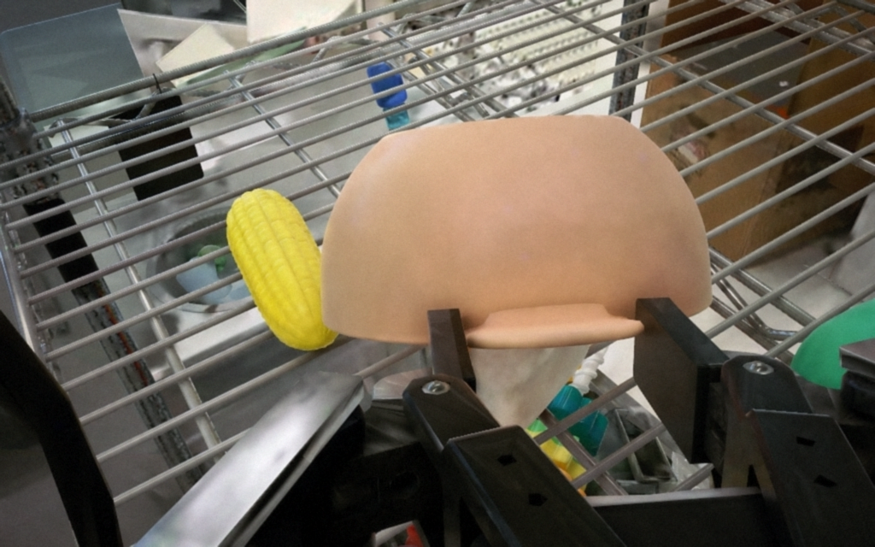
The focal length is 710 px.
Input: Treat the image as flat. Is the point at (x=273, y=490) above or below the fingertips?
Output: Below.
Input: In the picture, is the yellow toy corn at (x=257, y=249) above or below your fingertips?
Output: Above.
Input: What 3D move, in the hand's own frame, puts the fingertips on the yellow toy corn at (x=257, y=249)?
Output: 9.1cm left / 1.0cm down / 11.5cm forward.
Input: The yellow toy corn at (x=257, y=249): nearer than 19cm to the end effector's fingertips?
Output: Yep.
